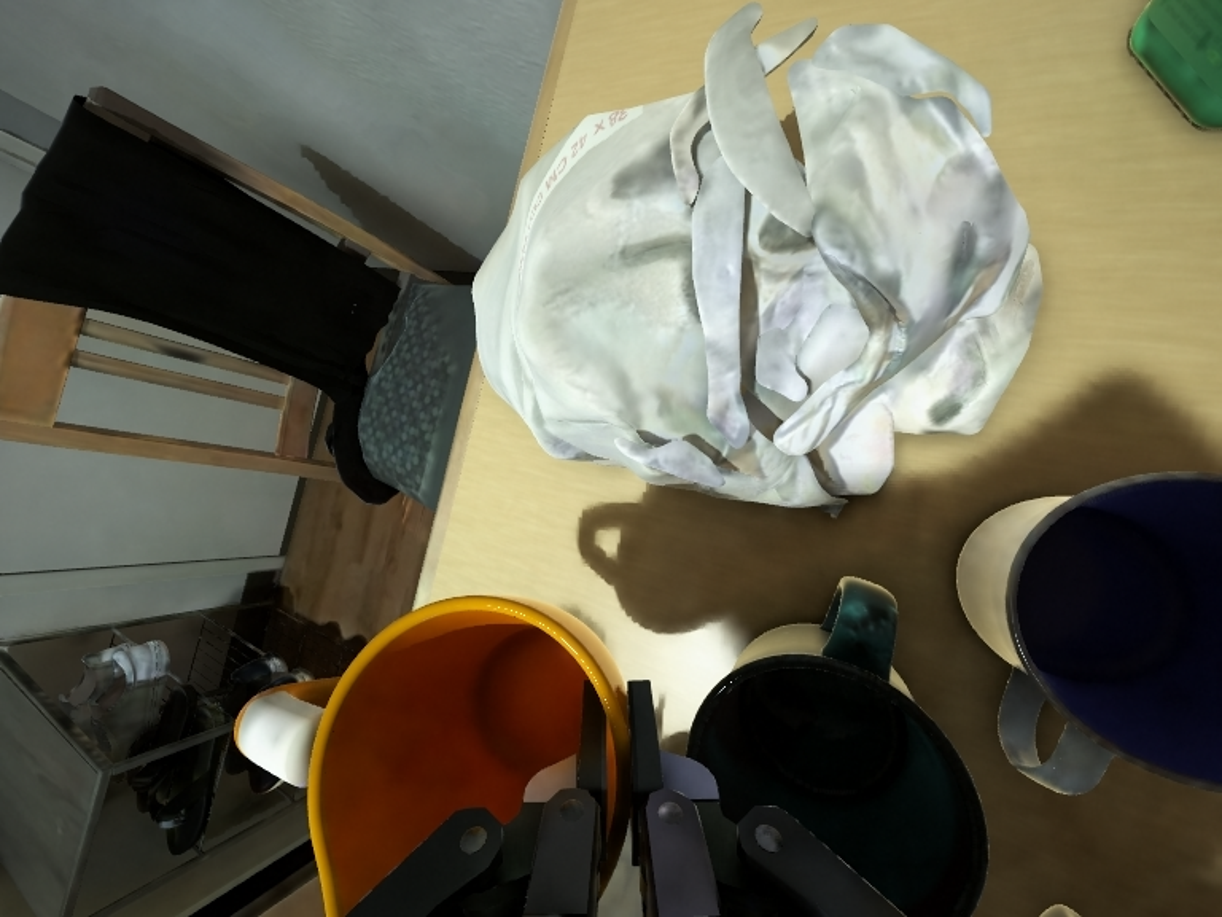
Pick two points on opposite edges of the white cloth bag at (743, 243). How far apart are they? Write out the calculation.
Actual span ≈ 21.6 cm
Opposite edges: (646, 104), (894, 459)
Span in pixels = sqrt((894 - 646)^2 + (459 - 104)^2) = 433 px
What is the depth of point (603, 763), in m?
0.109
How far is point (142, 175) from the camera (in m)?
0.577
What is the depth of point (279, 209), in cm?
120.1
